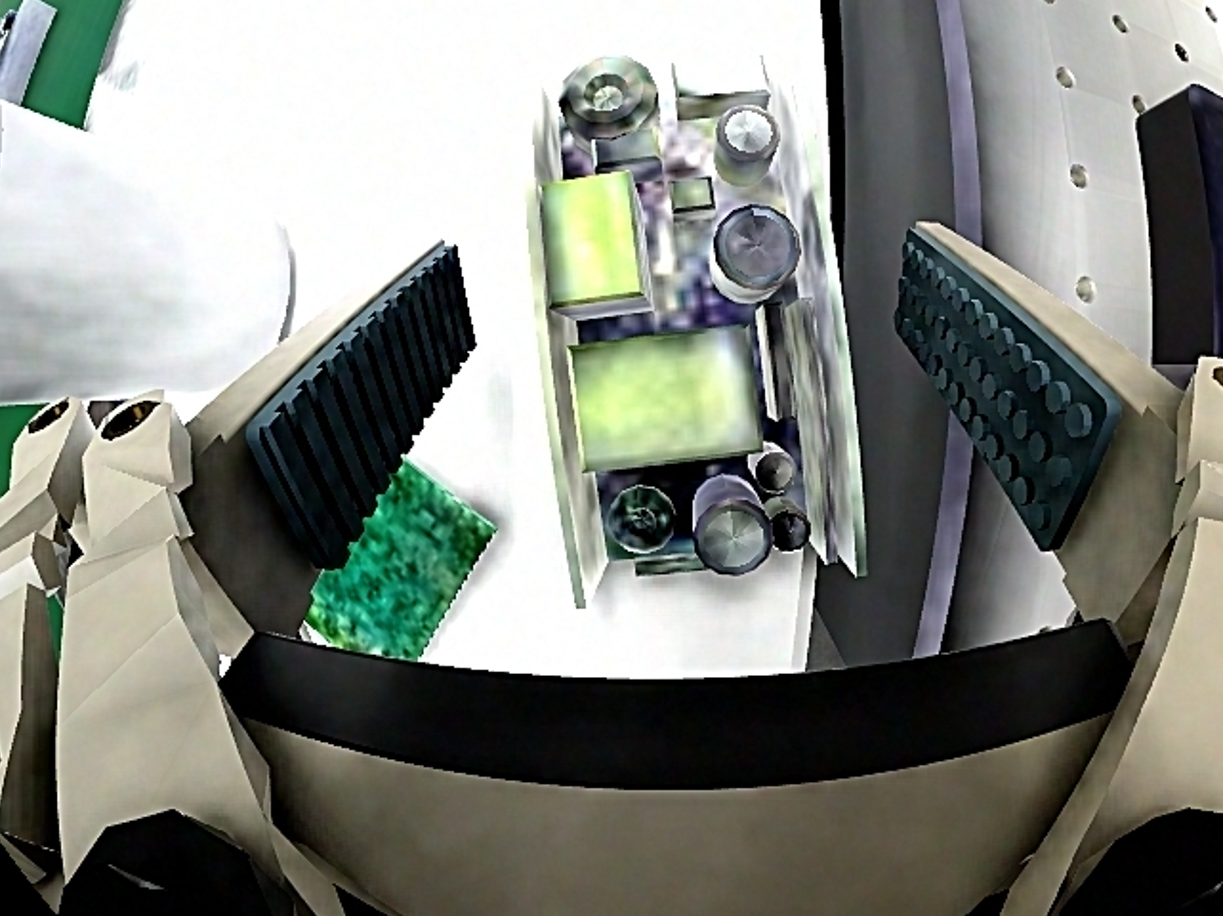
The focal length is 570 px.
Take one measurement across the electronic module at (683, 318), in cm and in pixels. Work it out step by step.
Physical span ≈ 5.1 cm
Opposite edges: (536, 336), (843, 300)
Span in pixels = √((843 - 536)² + (336 - 300)²) = 309 px
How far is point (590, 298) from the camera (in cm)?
9.1
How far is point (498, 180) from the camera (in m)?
0.12
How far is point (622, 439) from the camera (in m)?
0.09
